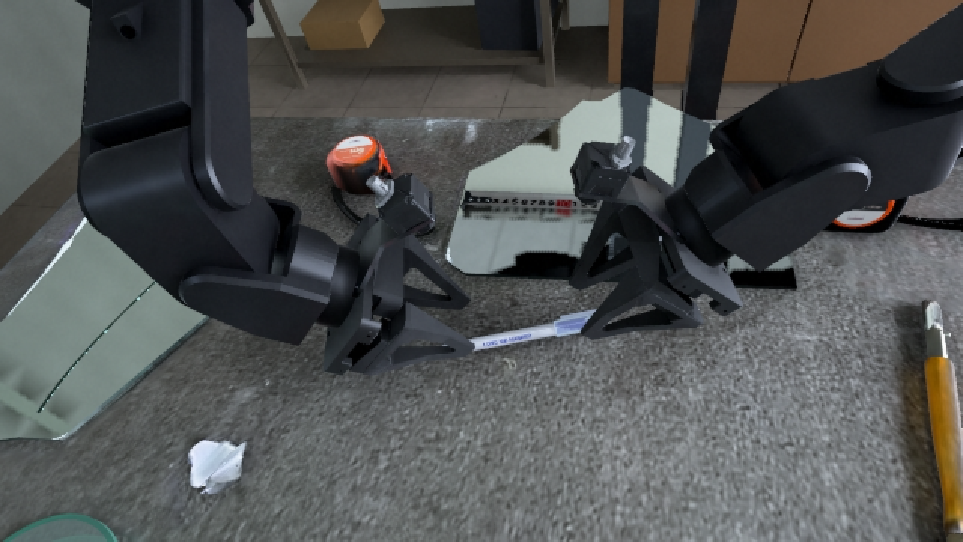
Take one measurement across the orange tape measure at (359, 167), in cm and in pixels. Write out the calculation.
Real size: about 8.0 cm
Opposite edges: (335, 201), (379, 141)
Size in the image = sqrt((379 - 335)^2 + (201 - 141)^2) = 74 px
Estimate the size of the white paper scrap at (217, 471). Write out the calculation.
Real size: about 4.0 cm
Opposite edges: (217, 442), (218, 492)
Size in the image = sqrt((218 - 217)^2 + (492 - 442)^2) = 50 px
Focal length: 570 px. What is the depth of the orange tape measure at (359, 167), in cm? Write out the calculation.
Depth = focal length * real size / size in the image = 570 * 8.0 / 74 = 61.6 cm
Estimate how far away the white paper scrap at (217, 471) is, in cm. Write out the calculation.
Depth = focal length * real size / size in the image = 570 * 4.0 / 50 = 45.6 cm
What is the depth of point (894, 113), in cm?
29.7
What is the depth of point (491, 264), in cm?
52.5
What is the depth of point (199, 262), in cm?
32.5
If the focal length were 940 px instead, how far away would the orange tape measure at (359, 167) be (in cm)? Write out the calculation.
Depth = focal length * real size / size in the image = 940 * 8.0 / 74 = 101.6 cm
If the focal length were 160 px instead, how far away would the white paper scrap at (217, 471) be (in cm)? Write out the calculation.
Depth = focal length * real size / size in the image = 160 * 4.0 / 50 = 12.8 cm
